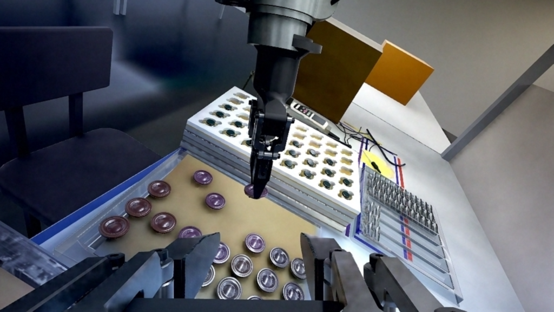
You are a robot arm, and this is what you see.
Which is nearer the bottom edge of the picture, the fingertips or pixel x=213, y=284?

pixel x=213, y=284

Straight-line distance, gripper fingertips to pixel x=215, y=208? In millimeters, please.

265

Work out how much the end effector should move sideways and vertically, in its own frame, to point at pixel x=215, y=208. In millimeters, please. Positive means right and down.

(-87, 28)

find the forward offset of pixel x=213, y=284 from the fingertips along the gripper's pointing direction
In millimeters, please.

174

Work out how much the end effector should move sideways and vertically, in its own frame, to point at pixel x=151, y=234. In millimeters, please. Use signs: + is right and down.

(-157, 51)

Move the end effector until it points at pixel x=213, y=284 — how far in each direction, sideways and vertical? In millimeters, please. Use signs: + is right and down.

(-71, 110)

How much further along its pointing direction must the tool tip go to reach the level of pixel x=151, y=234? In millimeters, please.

187

